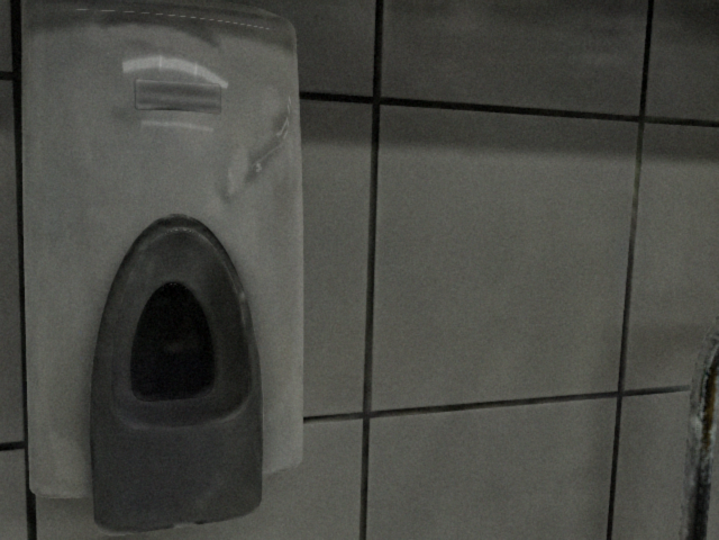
Question: i need the depth for the wall-mounted dispenser at (206, 401)
Give it in m. No need to be exact.
Answer: Approx. 0.32 m.

Question: i need the depth for pixel (537, 21)
Give it in m. No need to be exact.
Answer: Approx. 0.48 m.

Question: i need the depth for pixel (718, 86)
Give it in m. No need to be exact.
Answer: Approx. 0.53 m.

Question: i need the depth for pixel (339, 323)
Give it in m. No need to be exact.
Answer: Approx. 0.46 m.

